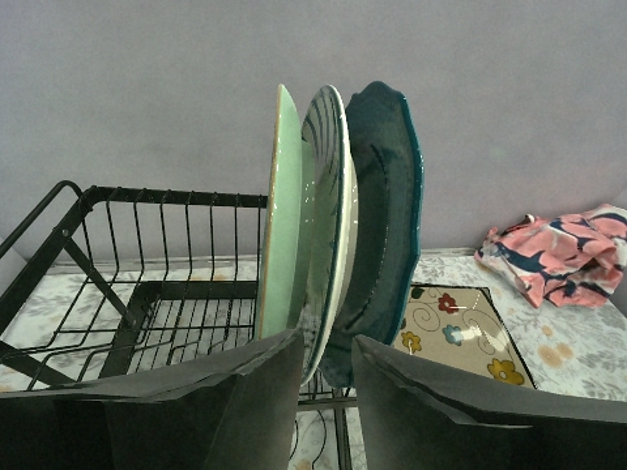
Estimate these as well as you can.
Input: Check if the surface at <503, 308> is closer to camera than the green plate near <285, 248>.
Output: no
Input: The surface at <369, 247> — depth? No need to be exact.
Output: 17 cm
Input: Depth to the surface at <511, 285>, please. No need to be exact.
Output: 58 cm
Input: Need depth of the pink cloth near <598, 242> from the camera. No need to be exact.
Output: 50 cm
